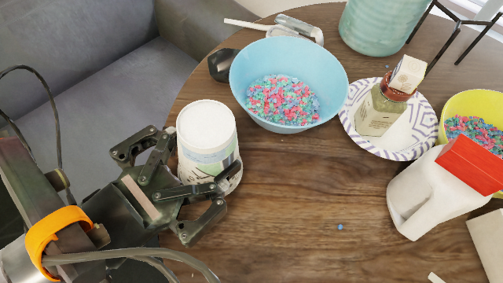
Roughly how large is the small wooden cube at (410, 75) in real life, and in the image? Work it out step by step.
Real size ≈ 3.8 cm
Opposite edges: (394, 69), (422, 80)
Apparent size = sqrt((422 - 394)^2 + (80 - 69)^2) = 30 px
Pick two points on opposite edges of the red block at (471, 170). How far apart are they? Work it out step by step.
Real size ≈ 4.1 cm
Opposite edges: (463, 182), (486, 149)
Apparent size = sqrt((486 - 463)^2 + (182 - 149)^2) = 40 px
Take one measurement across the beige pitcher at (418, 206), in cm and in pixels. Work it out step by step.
Real size ≈ 9.3 cm
Opposite edges: (395, 226), (456, 177)
Apparent size = sqrt((456 - 395)^2 + (226 - 177)^2) = 78 px
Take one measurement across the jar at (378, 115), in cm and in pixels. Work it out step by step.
Real size ≈ 5.4 cm
Opposite edges: (361, 103), (392, 124)
Apparent size = sqrt((392 - 361)^2 + (124 - 103)^2) = 37 px
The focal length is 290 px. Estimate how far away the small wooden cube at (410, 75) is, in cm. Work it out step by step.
Depth = focal length * real size / apparent size = 290 * 3.8 / 30 = 36.7 cm
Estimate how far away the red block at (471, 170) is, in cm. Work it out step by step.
Depth = focal length * real size / apparent size = 290 * 4.1 / 40 = 29.7 cm
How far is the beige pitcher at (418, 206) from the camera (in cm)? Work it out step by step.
Depth = focal length * real size / apparent size = 290 * 9.3 / 78 = 34.6 cm
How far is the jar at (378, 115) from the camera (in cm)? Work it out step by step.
Depth = focal length * real size / apparent size = 290 * 5.4 / 37 = 42.3 cm
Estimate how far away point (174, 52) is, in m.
1.42
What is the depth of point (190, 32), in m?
1.29
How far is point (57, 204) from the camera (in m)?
0.21
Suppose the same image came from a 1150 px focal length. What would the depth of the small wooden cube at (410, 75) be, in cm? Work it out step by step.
Depth = focal length * real size / apparent size = 1150 * 3.8 / 30 = 145.7 cm
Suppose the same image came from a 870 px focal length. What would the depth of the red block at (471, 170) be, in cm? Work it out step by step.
Depth = focal length * real size / apparent size = 870 * 4.1 / 40 = 89.2 cm
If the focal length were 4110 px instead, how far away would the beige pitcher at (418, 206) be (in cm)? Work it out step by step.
Depth = focal length * real size / apparent size = 4110 * 9.3 / 78 = 490.0 cm
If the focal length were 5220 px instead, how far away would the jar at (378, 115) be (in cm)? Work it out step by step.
Depth = focal length * real size / apparent size = 5220 * 5.4 / 37 = 761.8 cm
